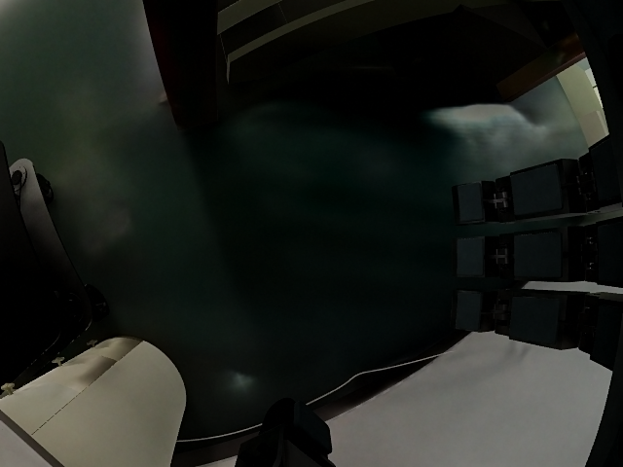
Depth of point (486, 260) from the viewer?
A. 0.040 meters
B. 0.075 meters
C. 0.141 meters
C. 0.141 meters
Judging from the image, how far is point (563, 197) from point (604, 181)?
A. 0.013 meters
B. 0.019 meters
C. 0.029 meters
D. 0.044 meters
C. 0.029 meters
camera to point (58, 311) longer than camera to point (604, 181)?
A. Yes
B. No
A. Yes
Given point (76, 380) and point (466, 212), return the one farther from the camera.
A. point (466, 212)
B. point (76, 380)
B. point (76, 380)
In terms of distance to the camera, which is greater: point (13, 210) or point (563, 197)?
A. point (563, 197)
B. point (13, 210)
B. point (13, 210)
